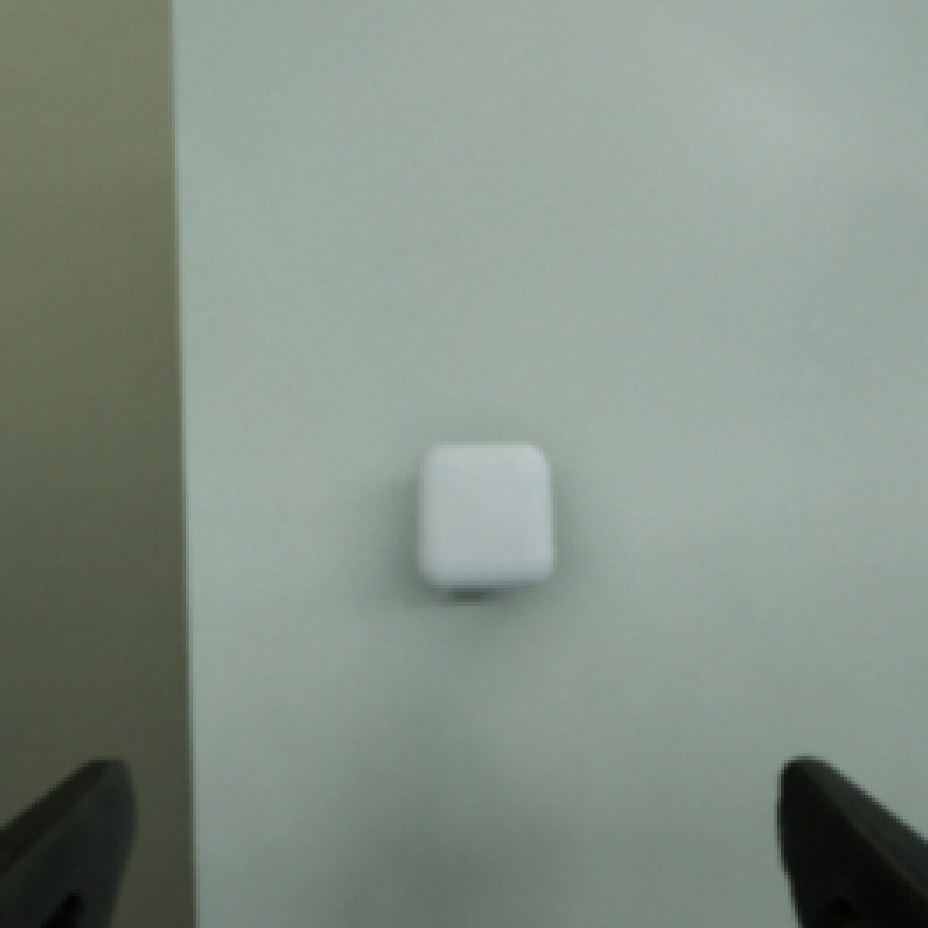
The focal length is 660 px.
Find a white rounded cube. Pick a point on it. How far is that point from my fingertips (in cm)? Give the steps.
Where the fingertips would meet: at (456, 787), depth ≈ 9.5 cm
White rounded cube: at (474, 544), depth ≈ 14.6 cm
Forward = object depth - fingertip depth = 14.6 - 9.5 = 5.1 cm
Right of the fingertips ≈ 0.5 cm
Down from the fingertips ≈ -2.3 cm
Total distance = √(forward² + right² + down²) = √(5.1² + 0.5² + (-2.3)²) = 5.6 cm
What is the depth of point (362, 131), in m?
0.225
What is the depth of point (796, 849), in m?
0.090
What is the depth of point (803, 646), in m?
0.177
